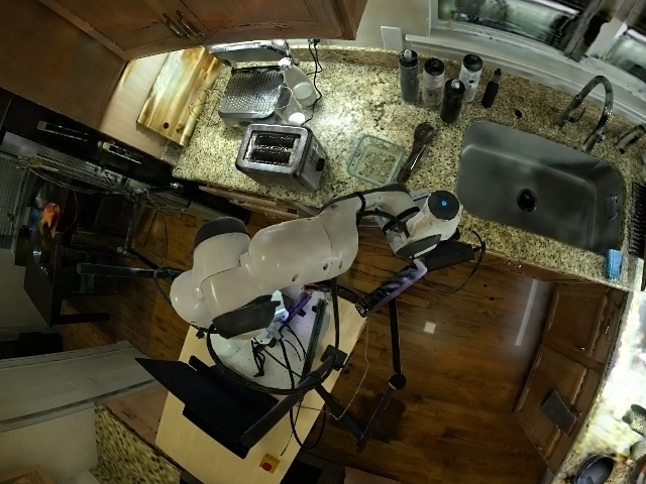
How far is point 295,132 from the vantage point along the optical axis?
3.038 feet

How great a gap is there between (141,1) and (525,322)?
2372mm

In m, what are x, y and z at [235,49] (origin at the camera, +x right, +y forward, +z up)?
(-0.325, 0.937, 0.715)

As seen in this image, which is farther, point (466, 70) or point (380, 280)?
point (380, 280)

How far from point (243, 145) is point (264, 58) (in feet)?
1.508

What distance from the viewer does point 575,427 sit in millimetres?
792

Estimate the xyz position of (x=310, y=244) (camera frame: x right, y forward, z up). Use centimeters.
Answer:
(-1.9, 45.2, -0.4)

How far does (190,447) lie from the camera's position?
1.157 meters

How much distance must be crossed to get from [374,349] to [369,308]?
4.469 ft

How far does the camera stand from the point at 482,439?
155.9 centimetres

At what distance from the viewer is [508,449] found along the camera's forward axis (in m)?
1.489

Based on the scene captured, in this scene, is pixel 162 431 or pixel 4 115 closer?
pixel 4 115

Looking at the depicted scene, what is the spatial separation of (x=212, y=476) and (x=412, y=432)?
1.299m

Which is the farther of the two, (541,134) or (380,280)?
(380,280)

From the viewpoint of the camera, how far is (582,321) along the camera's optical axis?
3.502 feet

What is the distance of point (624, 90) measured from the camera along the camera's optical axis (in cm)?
61.4

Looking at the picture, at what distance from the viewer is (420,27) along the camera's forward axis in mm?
806
